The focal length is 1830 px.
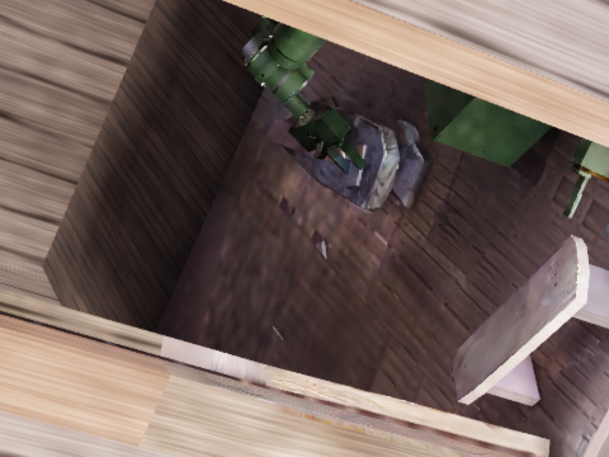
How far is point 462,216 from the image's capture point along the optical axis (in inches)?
156.35

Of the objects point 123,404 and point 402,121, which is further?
point 402,121

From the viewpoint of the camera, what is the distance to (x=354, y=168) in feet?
13.76

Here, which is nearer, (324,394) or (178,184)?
(324,394)

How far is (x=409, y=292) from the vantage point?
13.374 ft

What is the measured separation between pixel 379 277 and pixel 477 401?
0.58 m

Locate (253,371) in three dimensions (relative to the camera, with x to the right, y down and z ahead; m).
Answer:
(-0.088, 0.243, 3.126)

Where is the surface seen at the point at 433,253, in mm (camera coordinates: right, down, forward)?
(283, 54, 4034)

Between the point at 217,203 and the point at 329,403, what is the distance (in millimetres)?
1989

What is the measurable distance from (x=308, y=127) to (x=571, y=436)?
1.07 metres

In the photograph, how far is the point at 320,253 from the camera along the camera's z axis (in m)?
4.50

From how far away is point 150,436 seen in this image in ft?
9.89

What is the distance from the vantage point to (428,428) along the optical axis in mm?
3293

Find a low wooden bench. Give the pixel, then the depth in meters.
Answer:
(551,298), 3.323 meters

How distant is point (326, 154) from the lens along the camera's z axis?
163.61 inches

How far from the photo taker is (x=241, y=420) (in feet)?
10.04

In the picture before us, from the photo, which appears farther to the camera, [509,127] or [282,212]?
[282,212]

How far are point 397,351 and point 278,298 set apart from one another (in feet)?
2.14
